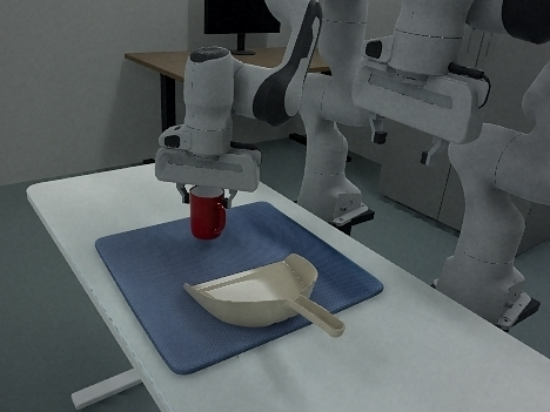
### farther from camera: the beige dustpan at (296, 281) than the blue placemat at (186, 326)? Answer yes or no.
Yes

### I need to know if the red cup at (203, 209) is closer than 65 cm to the camera. Answer yes or no.
No

### Is the spot at pixel (384, 106) located more distant from the camera compared to the spot at pixel (172, 135)? Answer yes or no.
No

### Distance of the spot at pixel (132, 250) from the lens, in cm? Number only.
97.0

### how far away is the spot at pixel (323, 36) from the camera in this shot
I need it in cm. Number only.
119.0

### Which object, the spot at pixel (108, 362) or the spot at pixel (516, 332), has more distance to the camera?
spot at pixel (516, 332)

### Can you tell if the spot at pixel (343, 301) is more than 40 cm away from the camera? Answer yes or no.
Yes

### How far is the blue placemat at (186, 326) to the red cup at (203, 209), in cm? Number only.
24.6

